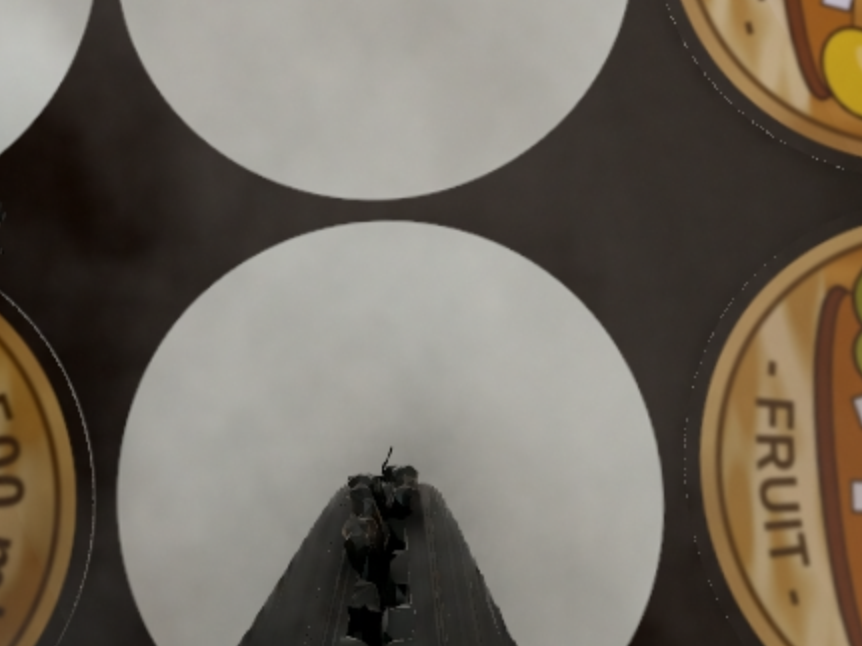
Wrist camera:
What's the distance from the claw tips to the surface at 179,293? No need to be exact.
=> 4 cm
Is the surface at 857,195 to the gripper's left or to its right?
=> right
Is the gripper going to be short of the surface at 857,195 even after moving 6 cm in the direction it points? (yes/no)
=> no
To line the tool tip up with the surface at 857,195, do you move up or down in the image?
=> up
